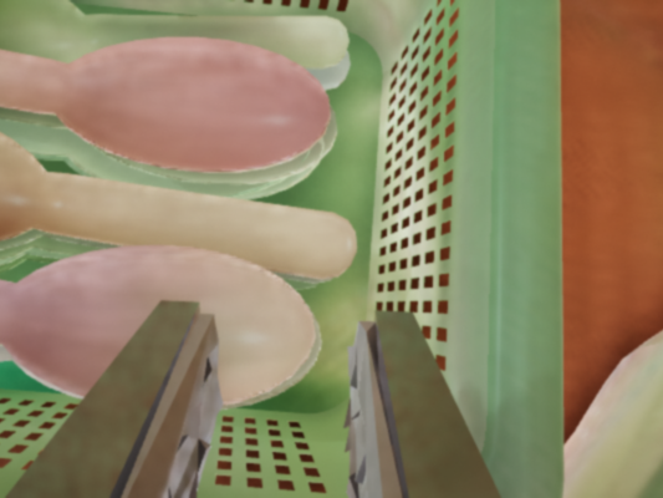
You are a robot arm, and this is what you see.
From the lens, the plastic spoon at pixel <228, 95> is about thirteen centimetres away.
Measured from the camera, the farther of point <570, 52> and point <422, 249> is point <570, 52>.
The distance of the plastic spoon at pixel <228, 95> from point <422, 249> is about five centimetres.
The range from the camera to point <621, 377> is thirteen centimetres.
